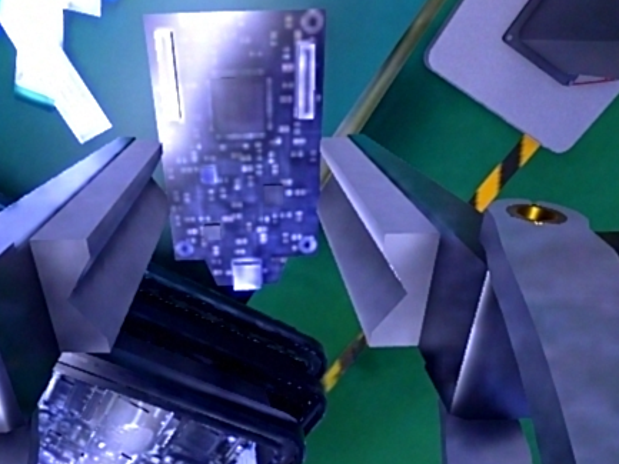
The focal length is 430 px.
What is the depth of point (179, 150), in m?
0.110
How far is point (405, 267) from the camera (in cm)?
6.0
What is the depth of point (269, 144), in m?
0.109
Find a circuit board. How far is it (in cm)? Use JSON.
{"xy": [250, 196], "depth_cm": 11.5}
